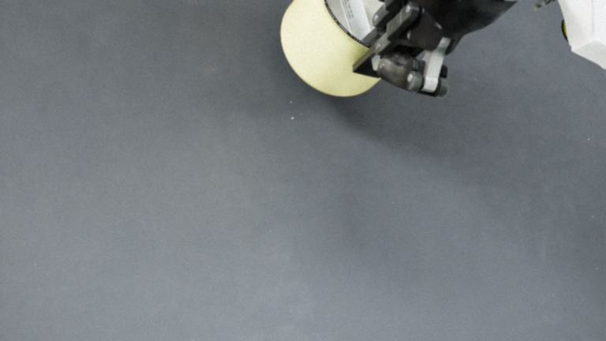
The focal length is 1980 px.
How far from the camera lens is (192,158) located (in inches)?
56.00

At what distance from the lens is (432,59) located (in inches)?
51.35

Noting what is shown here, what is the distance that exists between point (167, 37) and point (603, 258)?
1.264 feet

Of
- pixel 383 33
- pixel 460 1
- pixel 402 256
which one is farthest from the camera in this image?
pixel 402 256

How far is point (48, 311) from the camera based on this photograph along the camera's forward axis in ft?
4.356

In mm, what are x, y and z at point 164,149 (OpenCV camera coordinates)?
(-99, -15, 1415)

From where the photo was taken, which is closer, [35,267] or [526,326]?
[35,267]

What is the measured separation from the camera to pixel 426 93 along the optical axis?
1.316 metres

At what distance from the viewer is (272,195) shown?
4.724 feet

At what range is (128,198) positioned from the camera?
138.7cm

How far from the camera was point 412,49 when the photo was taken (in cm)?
136.0

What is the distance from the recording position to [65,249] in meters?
1.351

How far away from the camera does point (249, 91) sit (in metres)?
1.466

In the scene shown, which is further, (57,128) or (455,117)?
(455,117)

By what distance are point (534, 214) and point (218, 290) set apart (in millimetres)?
285

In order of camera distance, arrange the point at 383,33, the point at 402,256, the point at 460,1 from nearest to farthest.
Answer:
the point at 460,1 < the point at 383,33 < the point at 402,256

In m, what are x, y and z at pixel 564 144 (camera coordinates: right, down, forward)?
(0.208, -0.021, 1.577)

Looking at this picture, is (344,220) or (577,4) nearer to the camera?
(577,4)

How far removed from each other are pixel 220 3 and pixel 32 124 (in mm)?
190

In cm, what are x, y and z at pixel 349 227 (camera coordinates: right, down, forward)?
(3.4, 4.2, 145.8)

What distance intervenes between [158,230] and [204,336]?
0.269 ft

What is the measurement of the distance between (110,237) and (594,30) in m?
0.363

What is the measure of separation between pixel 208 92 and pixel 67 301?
205 mm
